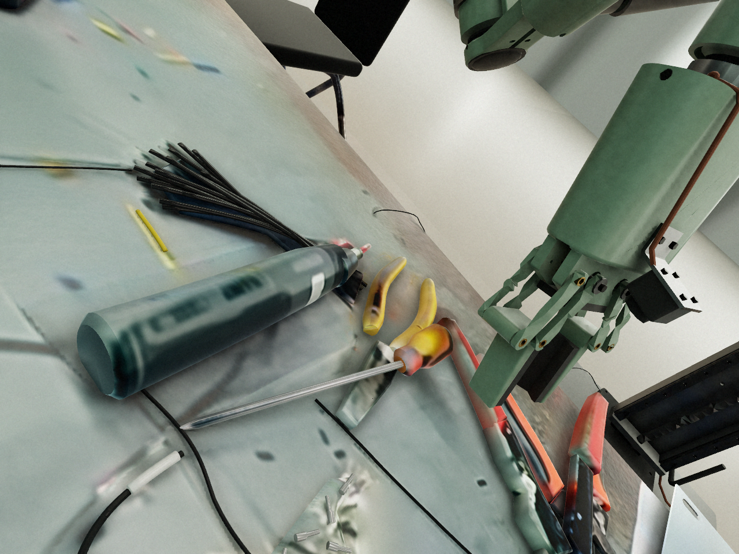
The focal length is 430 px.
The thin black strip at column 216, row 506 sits 184 mm from the camera.
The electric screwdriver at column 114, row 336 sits 171 mm from the camera.
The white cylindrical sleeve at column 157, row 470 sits 178 mm from the camera.
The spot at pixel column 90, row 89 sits 312 mm from the camera.
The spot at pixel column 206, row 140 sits 348 mm from the camera.
